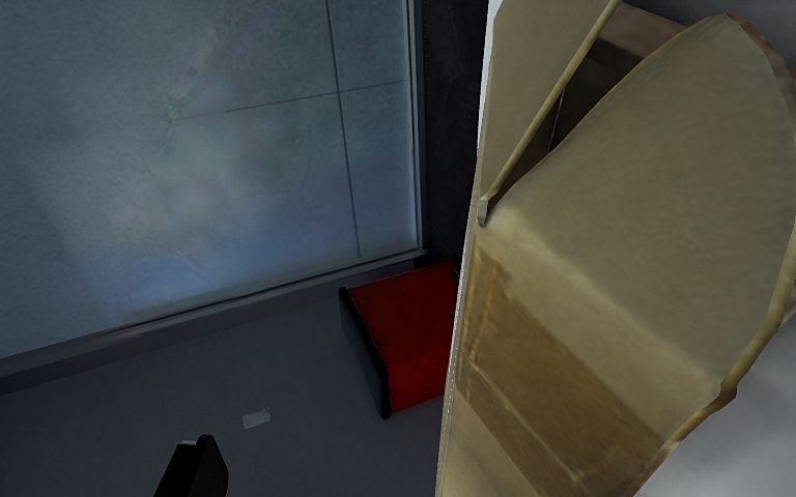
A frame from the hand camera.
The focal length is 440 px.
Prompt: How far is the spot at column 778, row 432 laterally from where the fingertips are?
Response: It's 132 mm to the right.

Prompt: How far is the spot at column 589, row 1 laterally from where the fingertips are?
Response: It's 34 mm to the right.

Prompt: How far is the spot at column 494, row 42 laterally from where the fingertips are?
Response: It's 33 mm to the right.

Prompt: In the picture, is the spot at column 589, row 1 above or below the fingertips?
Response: The spot at column 589, row 1 appears above the fingertips in the picture.

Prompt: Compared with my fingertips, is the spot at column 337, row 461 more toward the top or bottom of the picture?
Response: The spot at column 337, row 461 is nearer the bottom of the picture than the fingertips.

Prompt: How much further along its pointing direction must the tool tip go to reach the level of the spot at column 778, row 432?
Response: It's 12 mm.

